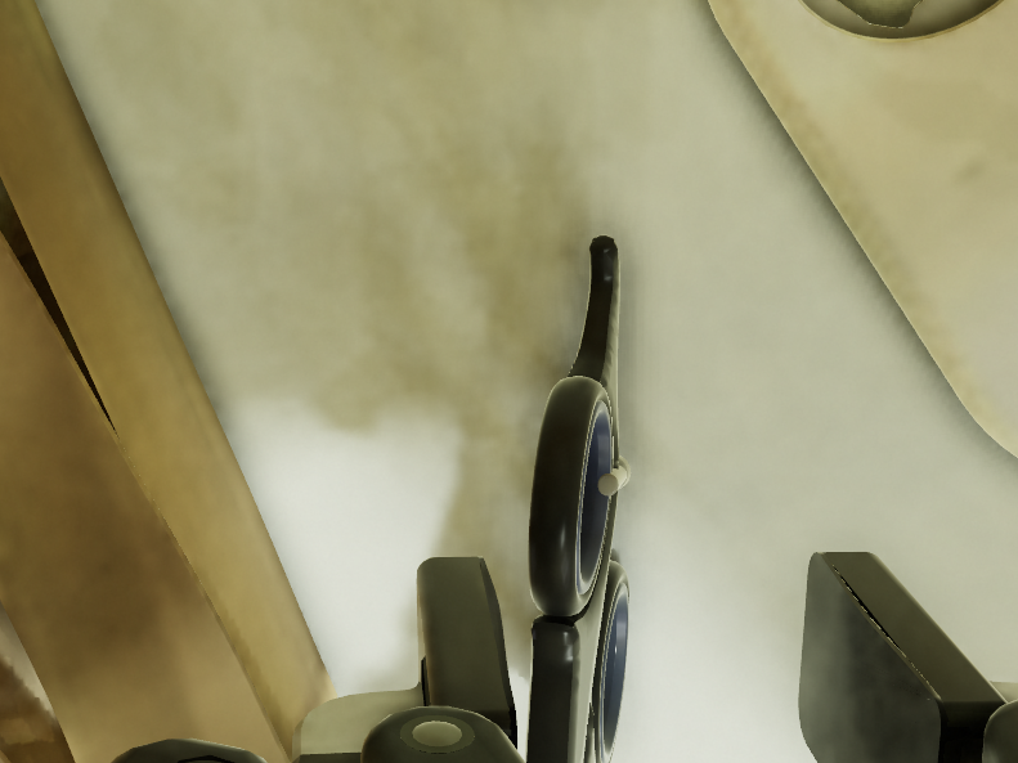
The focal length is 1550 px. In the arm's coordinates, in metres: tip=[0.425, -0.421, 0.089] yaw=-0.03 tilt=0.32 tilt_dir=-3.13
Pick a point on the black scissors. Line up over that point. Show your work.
Black scissors: pixel (574, 519)
Going straight down, the gripper lands at: (686, 479)
Offset right in the image ≈ -0.009 m
Offset up in the image ≈ 0.009 m, after correcting for the viewing angle (in raw pixels, the point is below the landing spot)
Image right, in the arm's axes = (cos(yaw), sin(yaw)) = (cos(-0.03), sin(-0.03)) = (1.000, -0.030)
Image up, in the arm's axes = (-sin(yaw), cos(yaw)) = (0.030, 1.000)
Move = offset right * image right + offset up * image up = -0.009 * (1.000, -0.030) + 0.009 * (0.030, 1.000) = (-0.009, 0.009) m
New position = tip + move = (0.425, -0.421) + (-0.009, 0.009) = (0.416, -0.412) m
Distance to move = sqrt((-0.009)^2 + 0.009^2) = 0.013 m
Lined up before the move (within 0.02 m)? 0.013 < 0.02, so yes
